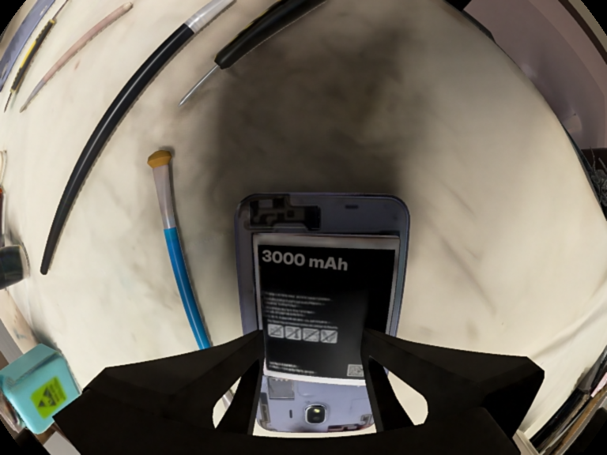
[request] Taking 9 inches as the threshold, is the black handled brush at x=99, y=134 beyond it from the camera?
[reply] No
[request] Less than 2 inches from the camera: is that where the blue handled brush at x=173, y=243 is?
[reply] No
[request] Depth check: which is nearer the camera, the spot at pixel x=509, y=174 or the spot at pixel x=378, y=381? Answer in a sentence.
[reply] The spot at pixel x=509, y=174 and the spot at pixel x=378, y=381 differ in depth, and the closer of them is the spot at pixel x=378, y=381.
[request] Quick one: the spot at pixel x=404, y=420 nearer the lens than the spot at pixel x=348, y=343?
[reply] Yes
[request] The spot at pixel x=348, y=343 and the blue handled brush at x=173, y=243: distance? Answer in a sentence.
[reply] The Euclidean distance from the spot at pixel x=348, y=343 to the blue handled brush at x=173, y=243 measures 3.8 inches.
